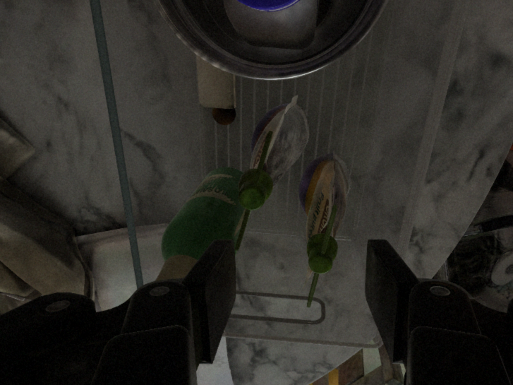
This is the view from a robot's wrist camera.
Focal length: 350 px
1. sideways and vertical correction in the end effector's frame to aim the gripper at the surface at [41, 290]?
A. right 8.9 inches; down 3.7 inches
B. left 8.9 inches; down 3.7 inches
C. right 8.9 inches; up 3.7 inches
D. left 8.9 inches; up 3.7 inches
B
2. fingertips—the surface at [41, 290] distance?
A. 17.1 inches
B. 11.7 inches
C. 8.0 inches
B
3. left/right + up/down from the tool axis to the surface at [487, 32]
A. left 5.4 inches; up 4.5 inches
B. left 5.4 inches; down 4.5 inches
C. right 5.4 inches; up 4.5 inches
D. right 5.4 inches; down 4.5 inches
C
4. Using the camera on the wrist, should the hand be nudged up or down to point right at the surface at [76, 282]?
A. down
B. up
A
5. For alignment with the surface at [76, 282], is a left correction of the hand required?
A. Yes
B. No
A
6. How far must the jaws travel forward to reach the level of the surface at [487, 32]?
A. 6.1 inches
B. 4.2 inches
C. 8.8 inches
A
